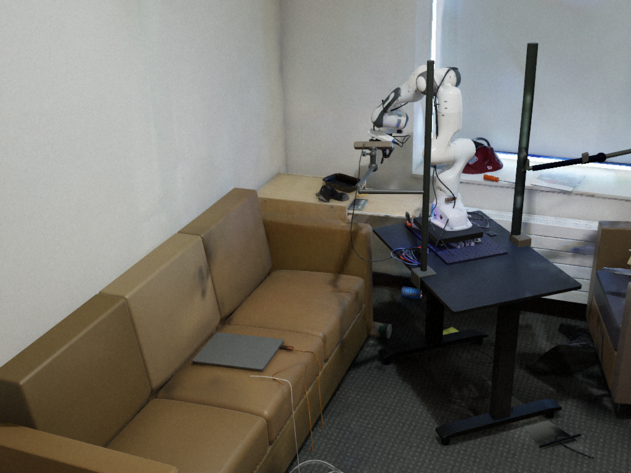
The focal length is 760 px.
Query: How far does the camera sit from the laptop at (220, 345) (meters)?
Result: roughly 3.36 m
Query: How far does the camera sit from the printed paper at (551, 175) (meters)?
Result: roughly 4.21 m
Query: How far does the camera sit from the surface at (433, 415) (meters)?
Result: roughly 3.57 m
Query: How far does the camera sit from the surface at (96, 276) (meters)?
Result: roughly 3.00 m
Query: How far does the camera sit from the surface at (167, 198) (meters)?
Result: roughly 3.41 m
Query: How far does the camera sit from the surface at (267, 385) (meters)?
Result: roughly 3.08 m
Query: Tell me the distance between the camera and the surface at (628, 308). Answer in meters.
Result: roughly 3.27 m
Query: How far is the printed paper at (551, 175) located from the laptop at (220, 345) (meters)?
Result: roughly 2.11 m
